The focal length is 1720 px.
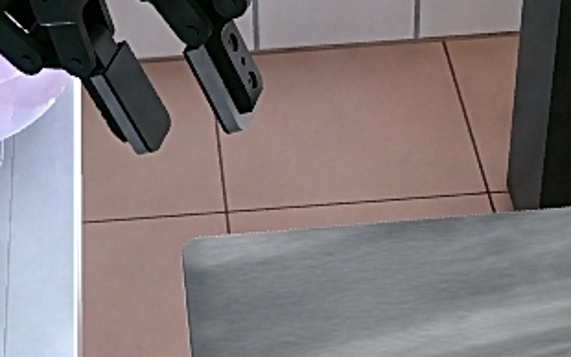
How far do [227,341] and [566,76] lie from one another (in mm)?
1023

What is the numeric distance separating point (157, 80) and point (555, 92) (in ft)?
1.977

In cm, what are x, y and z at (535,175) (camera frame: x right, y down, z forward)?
(26.2, -0.3, 183.0)

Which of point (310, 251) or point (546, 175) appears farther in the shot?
point (546, 175)

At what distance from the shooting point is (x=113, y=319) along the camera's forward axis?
182.8 cm

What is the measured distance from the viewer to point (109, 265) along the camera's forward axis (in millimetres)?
1891

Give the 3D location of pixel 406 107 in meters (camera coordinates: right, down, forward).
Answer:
(0.146, -0.086, 2.100)

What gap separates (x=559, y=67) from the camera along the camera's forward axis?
1.705 m

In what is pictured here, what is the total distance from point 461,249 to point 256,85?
221 millimetres

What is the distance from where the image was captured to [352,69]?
2.161 metres

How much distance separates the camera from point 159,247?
191.3 centimetres

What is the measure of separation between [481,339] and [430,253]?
58mm

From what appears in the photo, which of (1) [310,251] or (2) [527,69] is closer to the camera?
(1) [310,251]

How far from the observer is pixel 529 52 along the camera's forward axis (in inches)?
71.18

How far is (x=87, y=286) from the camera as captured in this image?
186.7cm

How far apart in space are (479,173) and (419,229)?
1209 millimetres

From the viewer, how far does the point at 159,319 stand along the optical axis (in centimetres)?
182.8

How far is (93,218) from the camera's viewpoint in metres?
1.952

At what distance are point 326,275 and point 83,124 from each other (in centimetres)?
133.1

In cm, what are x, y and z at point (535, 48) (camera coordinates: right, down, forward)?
(25.5, -13.3, 178.1)
